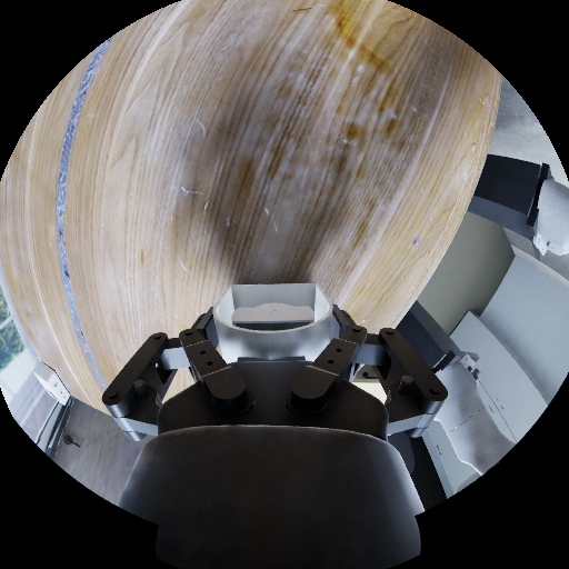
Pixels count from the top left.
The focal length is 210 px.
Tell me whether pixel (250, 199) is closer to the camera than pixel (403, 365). no
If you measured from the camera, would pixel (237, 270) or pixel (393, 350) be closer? Pixel (393, 350) is nearer the lens.
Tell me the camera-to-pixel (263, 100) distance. Approximately 12.2 centimeters.
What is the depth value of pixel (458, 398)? It's roughly 28.9 centimeters from the lens.
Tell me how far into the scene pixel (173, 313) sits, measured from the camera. 21.6 centimeters from the camera.
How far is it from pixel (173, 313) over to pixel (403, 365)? Estimated: 22.8 centimeters.
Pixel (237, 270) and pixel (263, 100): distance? The distance is about 15.8 centimeters.
